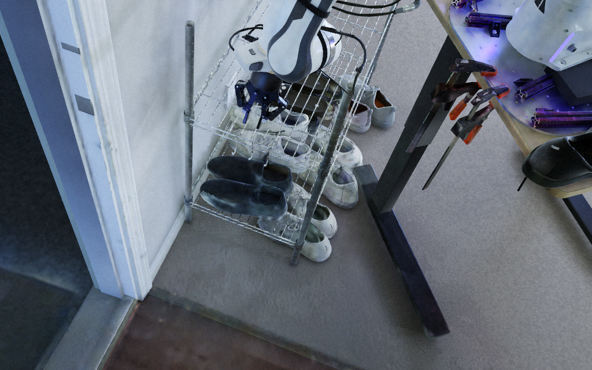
Let me know whether the point at 361,106 is farther from the camera than 100 centimetres.
=> Yep.
What's the distance to the wire rack at 340,112 from the camera position, in centimeters? Reply in plain English.
=> Depth: 127 centimetres.
The dark shoe at 252,198 — depth, in centimeters? Reply in plain English.
=> I'd say 180 centimetres.
Distance, the point at 14,122 to the dark shoe at 252,198, in centimeters? Reply in plain English.
=> That's roughly 103 centimetres.
What's the camera's distance to the black shoe at 552,158, in centimeters? Reply in plain English.
=> Approximately 104 centimetres.
